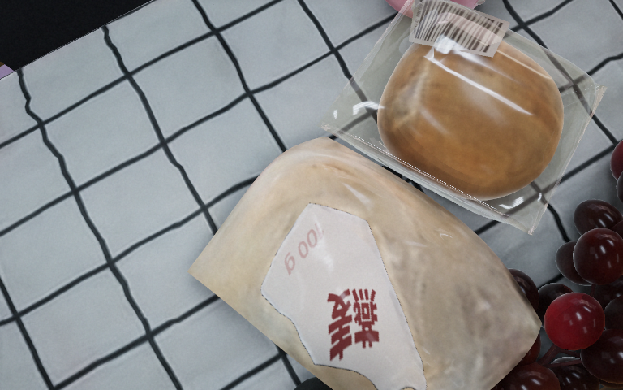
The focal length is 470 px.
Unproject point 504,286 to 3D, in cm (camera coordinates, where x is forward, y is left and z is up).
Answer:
(19.0, -7.8, -3.7)

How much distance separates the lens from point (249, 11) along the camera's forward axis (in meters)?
0.241

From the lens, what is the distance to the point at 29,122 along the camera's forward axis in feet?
0.749

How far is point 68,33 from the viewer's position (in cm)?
41.2

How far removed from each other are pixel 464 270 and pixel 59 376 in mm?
182

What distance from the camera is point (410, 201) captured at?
193 millimetres

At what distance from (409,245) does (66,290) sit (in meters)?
0.157

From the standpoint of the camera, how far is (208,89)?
233 millimetres

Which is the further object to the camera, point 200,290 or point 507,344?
point 200,290

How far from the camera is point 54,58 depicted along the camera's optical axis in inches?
9.42

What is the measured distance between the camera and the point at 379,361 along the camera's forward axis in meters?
0.176

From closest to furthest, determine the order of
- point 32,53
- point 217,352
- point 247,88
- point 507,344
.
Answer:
point 507,344 < point 217,352 < point 247,88 < point 32,53

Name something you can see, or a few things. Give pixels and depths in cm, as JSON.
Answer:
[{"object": "brown bun", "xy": [458, 84], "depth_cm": 18.6}]

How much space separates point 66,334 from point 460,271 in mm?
176

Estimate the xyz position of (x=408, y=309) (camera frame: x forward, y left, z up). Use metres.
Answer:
(0.178, -0.037, -0.044)

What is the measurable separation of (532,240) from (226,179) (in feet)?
0.490

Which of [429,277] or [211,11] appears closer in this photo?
[429,277]

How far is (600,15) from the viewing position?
0.246 meters
